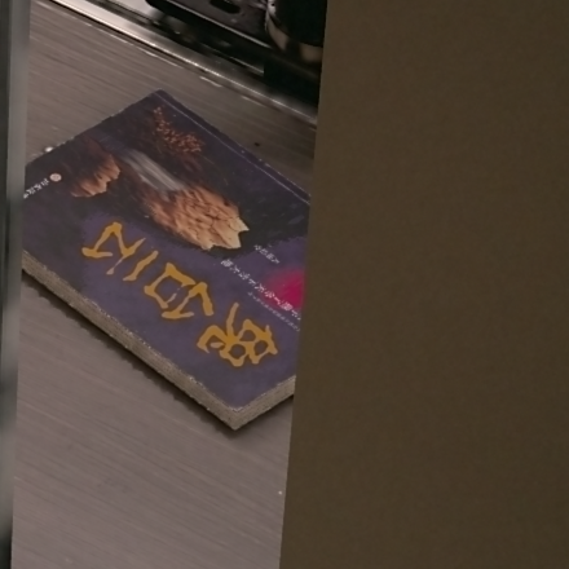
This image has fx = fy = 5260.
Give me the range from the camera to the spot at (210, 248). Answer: 2.71 meters
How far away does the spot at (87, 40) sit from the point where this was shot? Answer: 2.86 meters
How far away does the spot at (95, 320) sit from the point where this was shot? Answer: 2.68 meters
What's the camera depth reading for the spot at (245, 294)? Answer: 2.69 meters
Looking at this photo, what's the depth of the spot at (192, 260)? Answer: 2.71 meters
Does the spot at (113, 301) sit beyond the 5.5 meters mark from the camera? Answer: no
